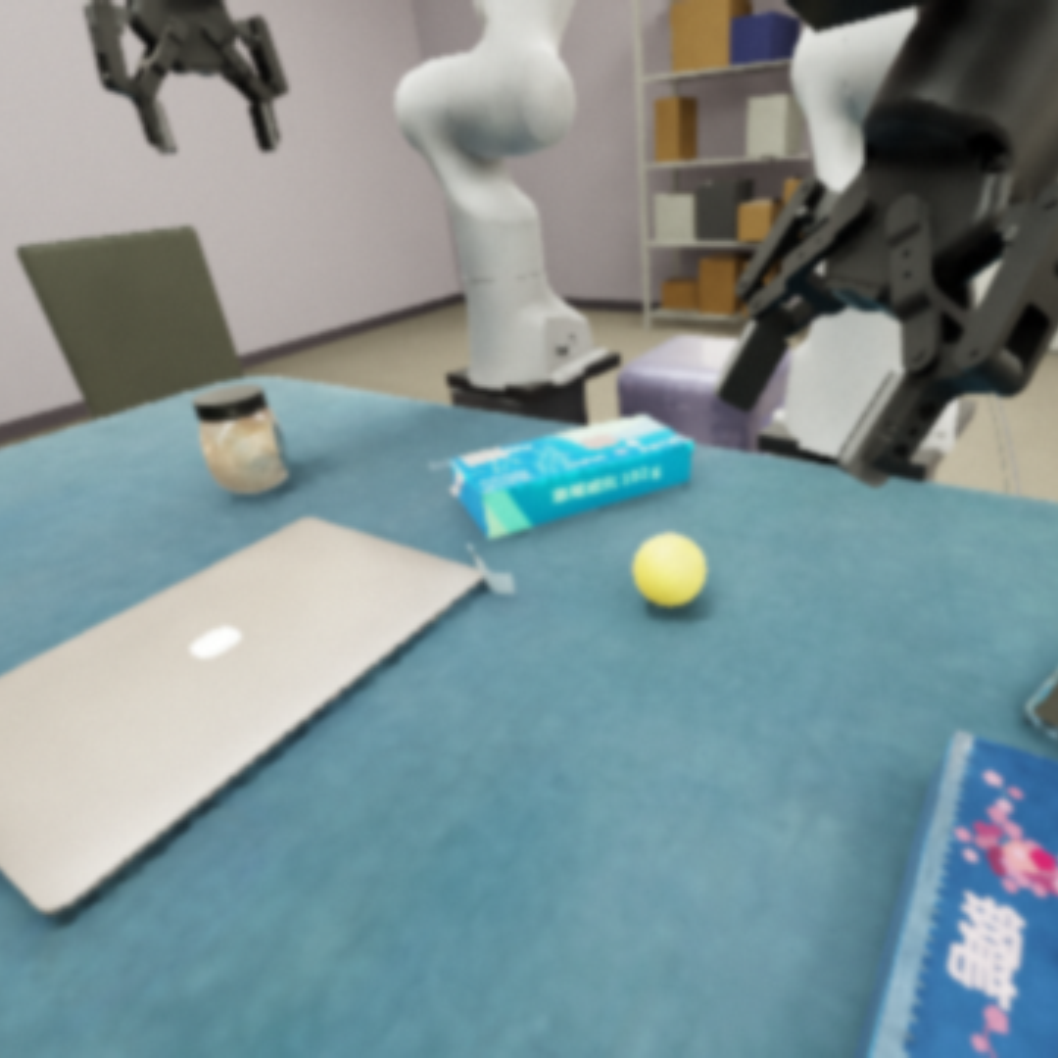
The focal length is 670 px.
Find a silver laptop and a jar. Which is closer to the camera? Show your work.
Silver laptop: at (69, 803), depth ≈ 34.5 cm
Jar: at (263, 442), depth ≈ 66.2 cm
Compare the depths: 34.5 < 66.2
Closer to the camera: silver laptop
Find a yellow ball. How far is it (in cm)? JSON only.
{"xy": [683, 565], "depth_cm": 45.2}
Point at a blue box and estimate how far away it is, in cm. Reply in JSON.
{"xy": [997, 936], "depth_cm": 23.8}
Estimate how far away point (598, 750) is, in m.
0.37
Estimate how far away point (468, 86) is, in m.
0.76
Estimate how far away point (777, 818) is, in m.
0.33
